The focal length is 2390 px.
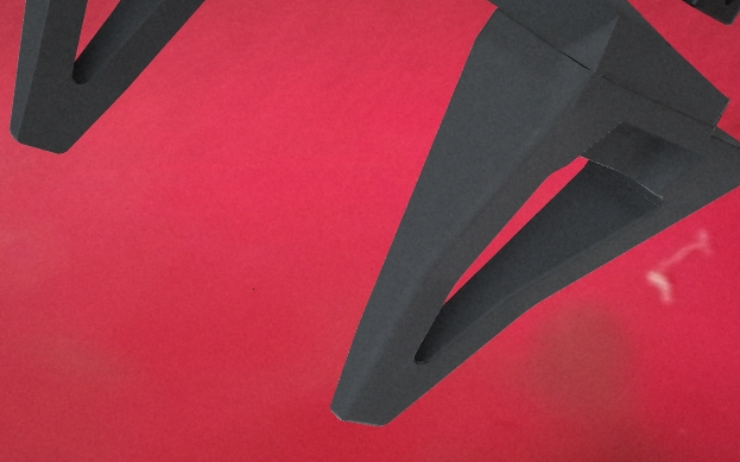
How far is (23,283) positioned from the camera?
1433 mm

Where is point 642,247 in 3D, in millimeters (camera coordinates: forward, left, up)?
(1359, -155, -9)

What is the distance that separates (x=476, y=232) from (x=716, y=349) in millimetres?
925

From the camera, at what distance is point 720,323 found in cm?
129.8

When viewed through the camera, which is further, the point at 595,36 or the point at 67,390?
the point at 67,390

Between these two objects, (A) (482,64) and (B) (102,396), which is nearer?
(A) (482,64)

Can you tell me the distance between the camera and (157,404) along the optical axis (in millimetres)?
1325

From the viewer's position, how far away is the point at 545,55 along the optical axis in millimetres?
356

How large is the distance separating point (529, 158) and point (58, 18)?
11.4cm

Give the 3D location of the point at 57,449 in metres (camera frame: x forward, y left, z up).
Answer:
(1.310, 0.172, -0.120)

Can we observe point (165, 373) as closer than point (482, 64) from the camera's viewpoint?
No

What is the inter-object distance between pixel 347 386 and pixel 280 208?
41.48 inches

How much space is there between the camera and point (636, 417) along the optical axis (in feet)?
4.108

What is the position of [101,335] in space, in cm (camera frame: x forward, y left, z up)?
(138.1, 15.5, -6.0)

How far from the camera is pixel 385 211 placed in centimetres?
142.6

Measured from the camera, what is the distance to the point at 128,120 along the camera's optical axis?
154.9 cm

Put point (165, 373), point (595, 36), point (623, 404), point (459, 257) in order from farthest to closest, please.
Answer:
point (165, 373), point (623, 404), point (459, 257), point (595, 36)

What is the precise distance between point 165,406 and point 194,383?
23 mm

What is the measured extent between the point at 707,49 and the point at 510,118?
1.158 meters

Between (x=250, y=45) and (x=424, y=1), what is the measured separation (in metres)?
0.121

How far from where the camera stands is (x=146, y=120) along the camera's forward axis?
1.545 m

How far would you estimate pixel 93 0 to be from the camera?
5.488 feet

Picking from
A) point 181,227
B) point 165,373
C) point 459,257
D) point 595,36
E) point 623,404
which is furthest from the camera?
point 181,227
